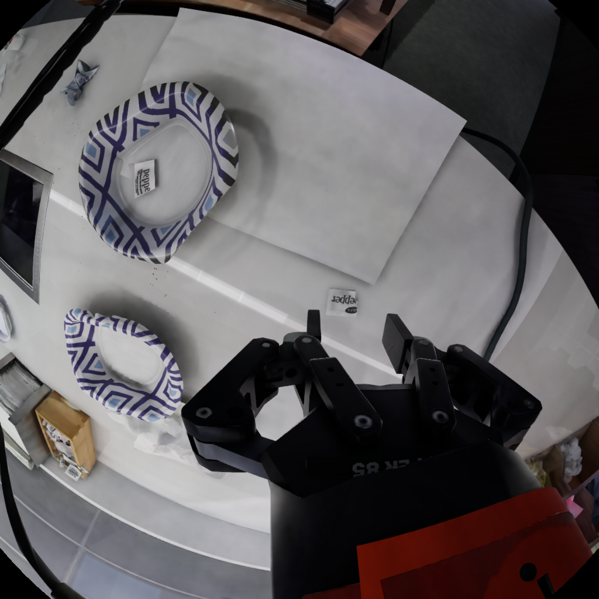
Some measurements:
Can you tell whether the small pepper packet at pixel (336, 298) is broader than 60 mm? Return a boolean.
False
Work out how far the small pepper packet at pixel (336, 298) is from the camera's viewpoint. Report lengths in millimeters. Use a full sentence.
The camera is separated from the small pepper packet at pixel (336, 298) by 234 mm.
Which one's nearer, the purple patterned paper bowl at pixel (129, 378) or the power cord at pixel (521, 276)? Use a full sentence.
Checking the purple patterned paper bowl at pixel (129, 378) against the power cord at pixel (521, 276), the one with less depth is the power cord.
Find the depth of the paper bowl at pixel (174, 117). Report lengths in millimeters. Use a full sentence.
The paper bowl at pixel (174, 117) sits 170 mm from the camera.
